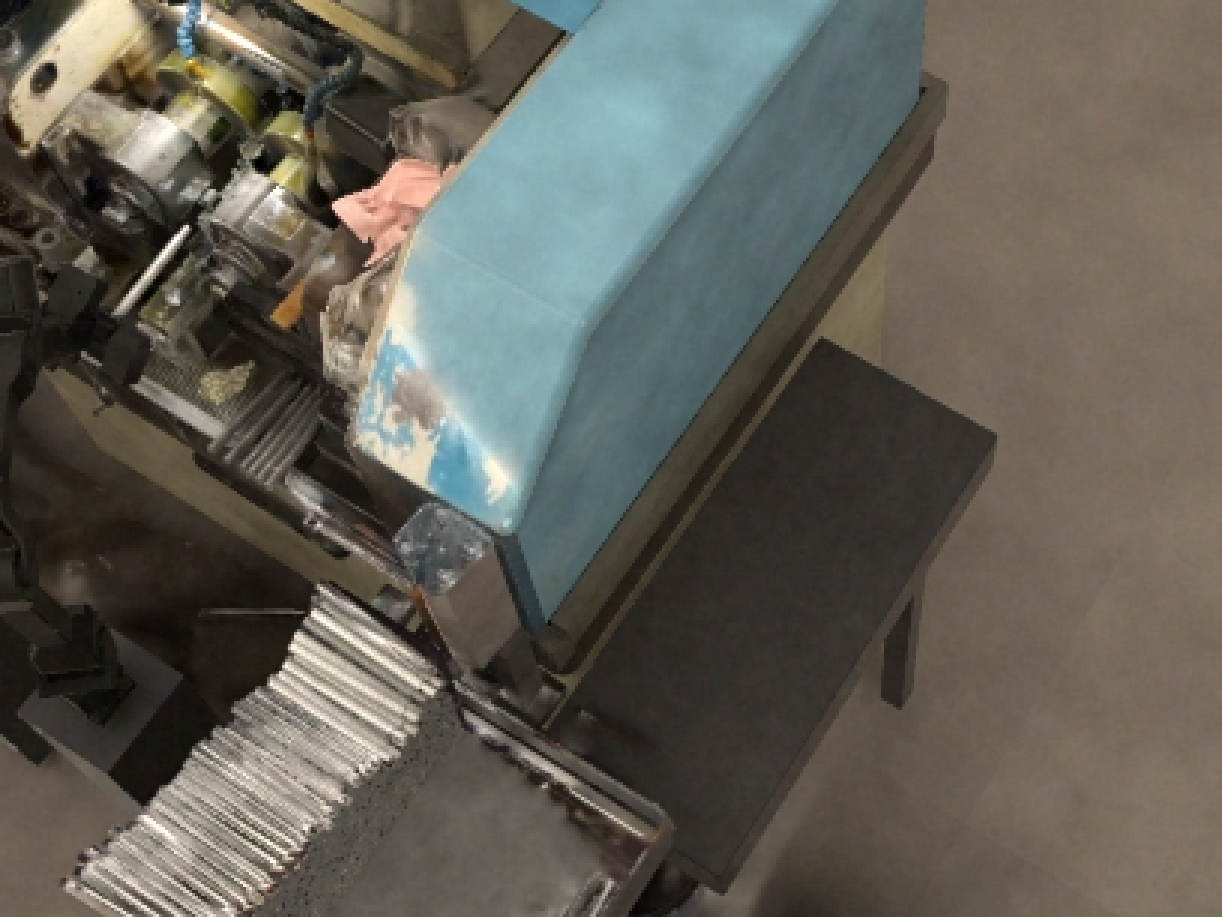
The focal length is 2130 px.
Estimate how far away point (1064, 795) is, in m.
3.368
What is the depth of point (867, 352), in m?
3.516
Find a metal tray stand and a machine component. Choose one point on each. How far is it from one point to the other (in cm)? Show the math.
Metal tray stand: pixel (468, 822), depth ~ 253.2 cm
Machine component: pixel (250, 244), depth ~ 257.3 cm
Difference across the image ~ 73.7 cm
Depth difference = 257.3 - 253.2 = 4.1 cm
Distance = sqrt(difference across the image**2 + depth difference**2) = sqrt(73.7**2 + 4.1**2) = 73.8 cm
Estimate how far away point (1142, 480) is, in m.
3.630
